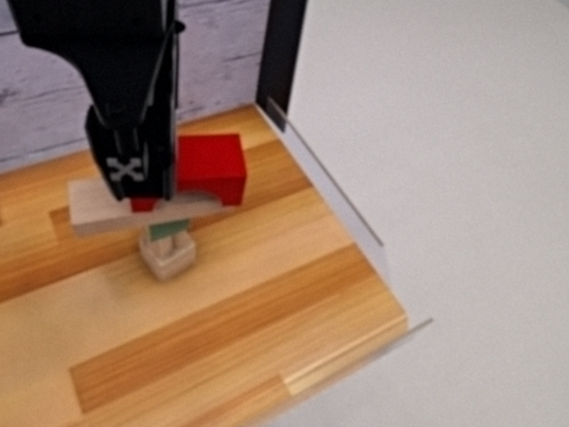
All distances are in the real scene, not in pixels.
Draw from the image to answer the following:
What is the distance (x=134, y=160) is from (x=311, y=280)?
0.756 ft

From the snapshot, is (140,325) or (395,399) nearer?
(140,325)

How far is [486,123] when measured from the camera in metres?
1.606

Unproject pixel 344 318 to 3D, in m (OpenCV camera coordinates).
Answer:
(0.042, 0.076, 0.336)

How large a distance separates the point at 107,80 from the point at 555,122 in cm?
186.3

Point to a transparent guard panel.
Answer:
(332, 375)

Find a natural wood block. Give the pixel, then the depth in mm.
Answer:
[165, 273], 313 mm

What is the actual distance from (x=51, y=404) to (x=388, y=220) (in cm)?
111.2

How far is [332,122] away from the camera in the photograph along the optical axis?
1477mm

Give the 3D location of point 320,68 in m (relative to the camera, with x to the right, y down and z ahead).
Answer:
(0.127, -0.522, 1.624)

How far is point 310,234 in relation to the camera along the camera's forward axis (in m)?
0.372

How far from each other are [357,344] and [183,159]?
0.186 m

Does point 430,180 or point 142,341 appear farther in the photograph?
point 430,180

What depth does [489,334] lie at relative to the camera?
1.153 meters

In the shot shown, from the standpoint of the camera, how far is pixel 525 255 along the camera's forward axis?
1.310 metres

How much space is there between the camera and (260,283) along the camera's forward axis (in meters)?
0.339

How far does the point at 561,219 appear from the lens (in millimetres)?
1412

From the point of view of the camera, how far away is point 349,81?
1611mm

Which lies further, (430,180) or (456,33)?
(456,33)
